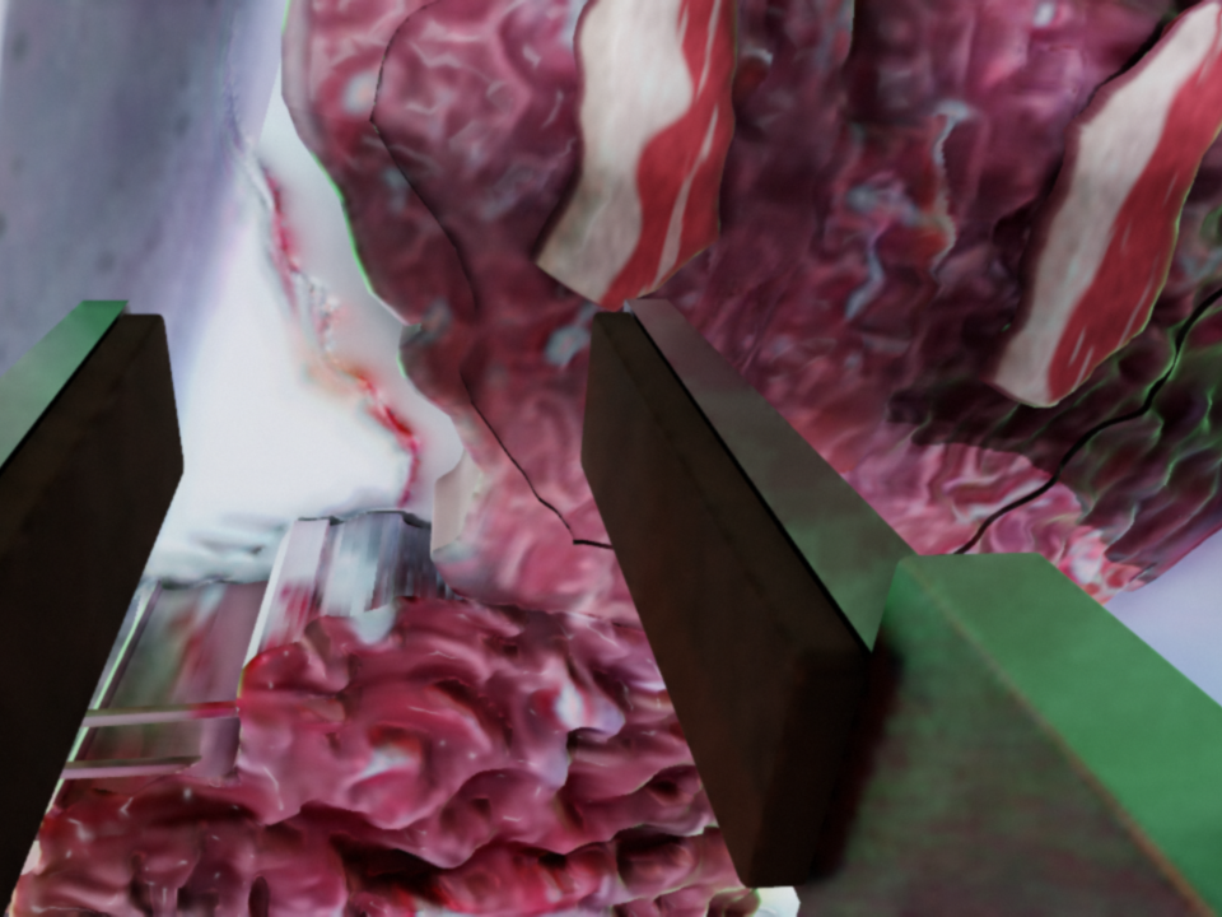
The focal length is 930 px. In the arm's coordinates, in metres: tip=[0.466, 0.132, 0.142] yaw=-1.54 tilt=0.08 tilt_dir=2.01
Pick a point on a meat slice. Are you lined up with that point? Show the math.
Meat slice: pixel (611, 256)
Spot straight below the gripper: (417, 210)
Gap right in the picture ≈ 0.028 m
Gap up in the picture ≈ -0.004 m
Picture right, in the arm's axes = (cos(yaw), sin(yaw)) = (cos(-1.54), sin(-1.54)) = (0.031, -1.000)
Picture up, in the arm's axes = (-sin(yaw), cos(yaw)) = (1.000, 0.031)
Move = gap right · picture right + gap up · picture up = 0.028 · (0.031, -1.000) + (-0.004) · (1.000, 0.031) = (-0.003, -0.028) m
Target = tip + move = (0.466, 0.132) + (-0.003, -0.028) = (0.463, 0.104) m
Distance to move = √((-0.003)² + (-0.028)²) = 0.028 m
Lined up (within 0.02 m)? 0.028 ≥ 0.02, so no
